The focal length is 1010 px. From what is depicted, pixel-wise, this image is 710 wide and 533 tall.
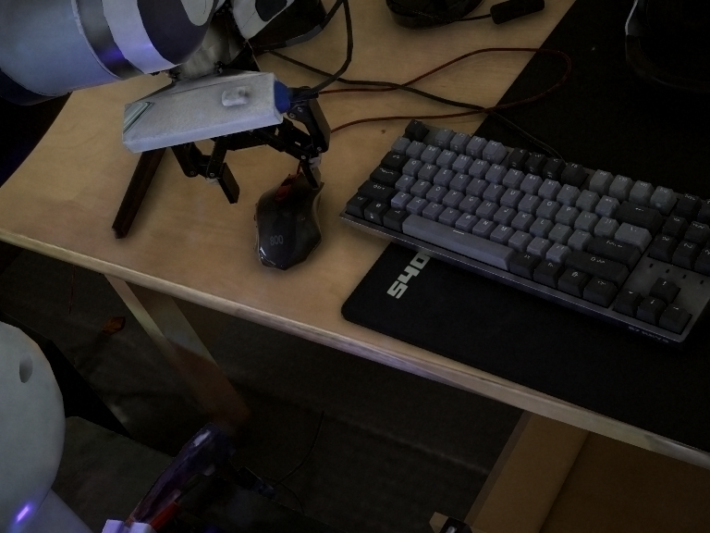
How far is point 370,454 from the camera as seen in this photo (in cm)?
173.3

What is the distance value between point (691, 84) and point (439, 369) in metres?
0.342

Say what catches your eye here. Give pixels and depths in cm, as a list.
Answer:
- black cable (403, 87): 109.7 cm

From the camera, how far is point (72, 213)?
3.778 feet

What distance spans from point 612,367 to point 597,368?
11mm

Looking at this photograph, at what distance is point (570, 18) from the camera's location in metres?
1.095

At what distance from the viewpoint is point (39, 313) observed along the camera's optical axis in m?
2.269

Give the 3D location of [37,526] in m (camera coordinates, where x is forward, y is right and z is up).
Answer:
(0.494, -0.155, -0.127)

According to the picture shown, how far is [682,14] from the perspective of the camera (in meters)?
1.012

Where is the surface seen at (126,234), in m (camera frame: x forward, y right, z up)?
(1.089, -0.247, 0.034)

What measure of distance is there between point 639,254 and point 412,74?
404 millimetres

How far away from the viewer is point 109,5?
69.1cm

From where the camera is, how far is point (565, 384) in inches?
30.88

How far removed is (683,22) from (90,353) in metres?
1.503

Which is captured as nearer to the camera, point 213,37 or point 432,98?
point 213,37

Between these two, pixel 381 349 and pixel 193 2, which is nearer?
pixel 193 2

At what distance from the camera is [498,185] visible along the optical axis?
90.9cm

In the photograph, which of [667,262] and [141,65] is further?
[667,262]
